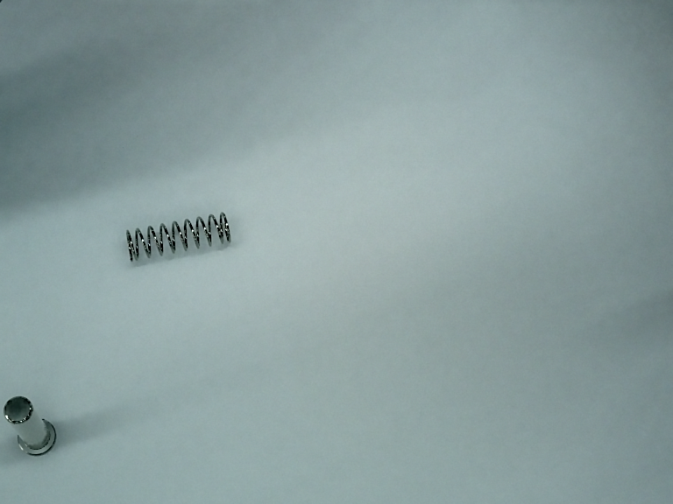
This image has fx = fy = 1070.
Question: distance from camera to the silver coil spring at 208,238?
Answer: Estimated at 0.520 meters.

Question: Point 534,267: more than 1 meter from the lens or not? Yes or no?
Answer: no

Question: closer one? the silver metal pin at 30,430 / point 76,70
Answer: The silver metal pin at 30,430 is closer to the camera.

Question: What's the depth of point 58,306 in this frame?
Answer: 0.513 meters or so.

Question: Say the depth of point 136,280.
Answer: It's roughly 0.522 meters from the lens.

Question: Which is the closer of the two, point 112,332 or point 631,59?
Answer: Should be point 112,332.

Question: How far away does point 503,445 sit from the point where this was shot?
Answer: Depth: 0.514 meters.

